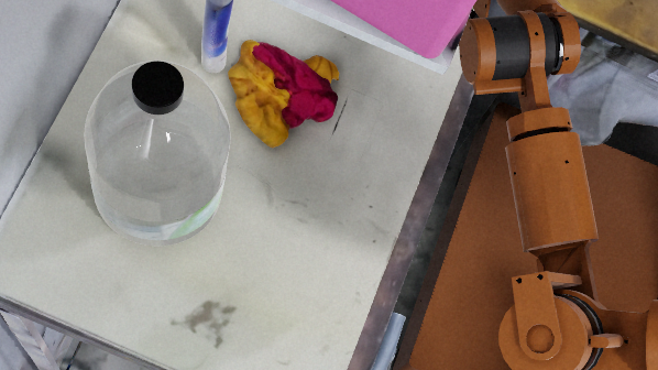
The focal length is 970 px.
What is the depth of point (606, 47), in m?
1.758
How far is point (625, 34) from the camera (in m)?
1.369
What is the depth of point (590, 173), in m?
1.927
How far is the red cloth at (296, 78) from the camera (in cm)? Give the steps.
True size ~ 10.9 cm
Edge pixels: (283, 49), (317, 122)
Size in the image = sqrt((317 - 283)**2 + (122 - 49)**2) = 81 px
Depth = focal length * true size / size in the image = 970 * 10.9 / 81 = 130.5 cm
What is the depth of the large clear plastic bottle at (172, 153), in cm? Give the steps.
True size ~ 14.9 cm
Edge pixels: (85, 153), (228, 153)
Size in the image = 228 - 85 = 143 px
Depth = focal length * true size / size in the image = 970 * 14.9 / 143 = 101.1 cm
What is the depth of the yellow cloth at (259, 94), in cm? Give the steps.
True size ~ 5.8 cm
Edge pixels: (236, 108), (275, 85)
Size in the image = sqrt((275 - 236)**2 + (108 - 85)**2) = 45 px
Depth = focal length * true size / size in the image = 970 * 5.8 / 45 = 125.0 cm
